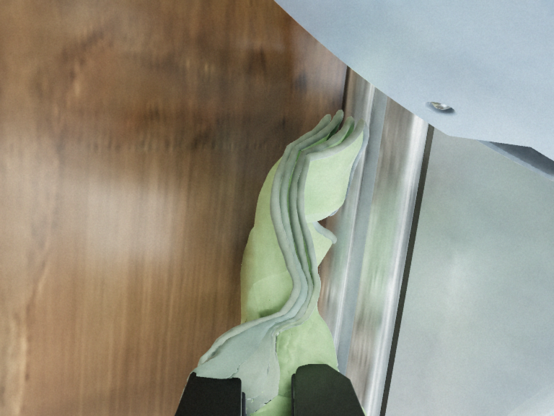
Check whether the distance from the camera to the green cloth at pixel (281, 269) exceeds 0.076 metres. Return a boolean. True
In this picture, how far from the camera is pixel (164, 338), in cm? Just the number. 18.1
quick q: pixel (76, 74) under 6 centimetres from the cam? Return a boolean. False
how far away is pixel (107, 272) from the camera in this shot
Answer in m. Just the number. 0.159
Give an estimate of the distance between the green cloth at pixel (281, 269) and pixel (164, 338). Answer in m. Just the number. 0.081
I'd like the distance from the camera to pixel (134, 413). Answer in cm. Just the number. 17.9
